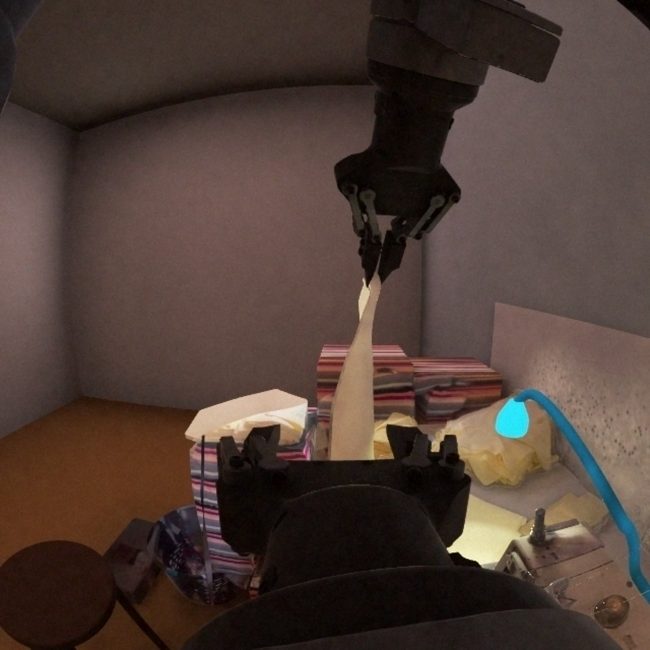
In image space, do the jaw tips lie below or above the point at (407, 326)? In the picture, the jaw tips are below the point at (407, 326).
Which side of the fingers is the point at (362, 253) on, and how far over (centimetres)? Probably 3 cm right.
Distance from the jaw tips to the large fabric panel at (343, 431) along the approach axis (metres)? Approximately 0.02 m.
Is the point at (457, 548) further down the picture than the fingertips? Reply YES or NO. YES.
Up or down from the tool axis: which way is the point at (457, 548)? Shift down.
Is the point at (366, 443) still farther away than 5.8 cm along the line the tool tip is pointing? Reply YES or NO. YES.
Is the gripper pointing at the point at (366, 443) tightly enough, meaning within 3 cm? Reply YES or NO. NO.
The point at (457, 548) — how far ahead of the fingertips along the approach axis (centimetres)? The point at (457, 548) is 22 cm ahead.
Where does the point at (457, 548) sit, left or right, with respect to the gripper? Right, that's it.
